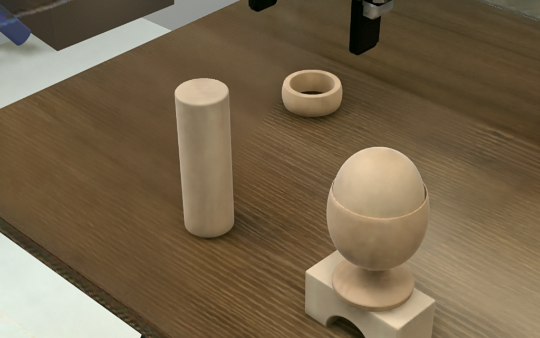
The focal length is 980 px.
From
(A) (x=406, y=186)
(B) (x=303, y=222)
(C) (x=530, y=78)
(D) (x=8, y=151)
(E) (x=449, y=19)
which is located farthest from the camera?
(E) (x=449, y=19)

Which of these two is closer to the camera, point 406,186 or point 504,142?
point 406,186

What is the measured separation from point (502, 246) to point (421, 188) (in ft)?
0.437

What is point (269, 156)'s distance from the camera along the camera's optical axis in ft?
2.093

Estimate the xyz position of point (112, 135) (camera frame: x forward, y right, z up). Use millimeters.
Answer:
(660, -107, 22)

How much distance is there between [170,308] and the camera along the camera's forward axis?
518mm

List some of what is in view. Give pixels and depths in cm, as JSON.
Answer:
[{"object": "wooden cylinder", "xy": [208, 141], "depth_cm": 52.9}, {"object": "wooden ring", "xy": [318, 105], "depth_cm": 67.0}, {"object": "wooden egg cup", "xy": [367, 254], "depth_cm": 44.7}]

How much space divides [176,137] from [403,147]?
0.152 m

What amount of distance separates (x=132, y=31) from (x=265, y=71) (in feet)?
5.513

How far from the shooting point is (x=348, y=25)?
2.607 ft

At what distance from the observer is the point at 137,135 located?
0.660 meters

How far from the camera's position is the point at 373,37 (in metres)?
0.622

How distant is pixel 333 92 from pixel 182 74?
4.94 inches

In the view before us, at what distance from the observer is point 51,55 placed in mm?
2263

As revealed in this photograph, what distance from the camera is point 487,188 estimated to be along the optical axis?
1.984ft

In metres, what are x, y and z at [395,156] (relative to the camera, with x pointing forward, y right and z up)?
(0.444, 0.057, 0.006)

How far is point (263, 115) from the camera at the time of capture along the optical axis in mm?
680

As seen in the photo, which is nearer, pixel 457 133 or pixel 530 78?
pixel 457 133
